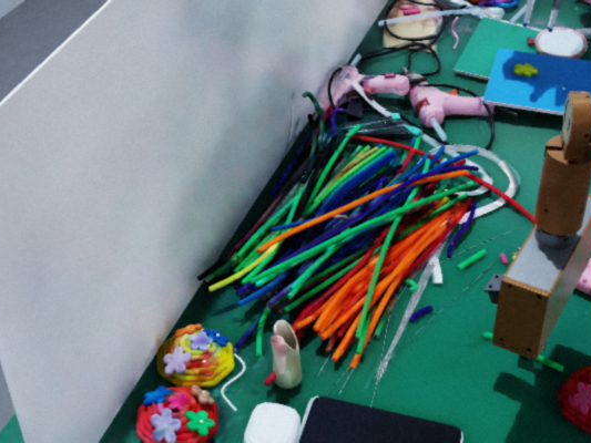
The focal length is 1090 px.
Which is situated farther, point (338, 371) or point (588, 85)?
point (588, 85)

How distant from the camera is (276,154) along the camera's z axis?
137.9 centimetres

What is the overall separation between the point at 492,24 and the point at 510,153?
0.31 m

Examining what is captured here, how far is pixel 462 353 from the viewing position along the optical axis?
1.15 m

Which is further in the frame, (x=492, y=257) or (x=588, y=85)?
(x=588, y=85)

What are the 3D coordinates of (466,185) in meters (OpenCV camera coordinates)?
(0.205, -0.043, 1.308)

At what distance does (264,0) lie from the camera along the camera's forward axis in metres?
1.23

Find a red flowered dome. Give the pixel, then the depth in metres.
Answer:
(183, 410), 1.048 metres

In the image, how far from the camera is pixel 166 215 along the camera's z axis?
43.37 inches

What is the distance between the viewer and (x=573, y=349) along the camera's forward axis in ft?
3.79

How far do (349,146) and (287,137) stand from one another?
0.09 meters

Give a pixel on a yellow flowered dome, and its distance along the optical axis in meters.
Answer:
(181, 352), 1.108 meters

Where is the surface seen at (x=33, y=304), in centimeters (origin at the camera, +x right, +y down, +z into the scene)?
(-21.5, 6.8, 89.1)

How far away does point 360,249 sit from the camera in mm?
1226

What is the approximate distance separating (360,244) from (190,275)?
7.74 inches

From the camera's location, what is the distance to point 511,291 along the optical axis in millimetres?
966

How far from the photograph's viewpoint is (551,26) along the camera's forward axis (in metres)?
1.39

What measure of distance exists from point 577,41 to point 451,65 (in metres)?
0.19

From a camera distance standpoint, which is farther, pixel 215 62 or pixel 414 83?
pixel 414 83
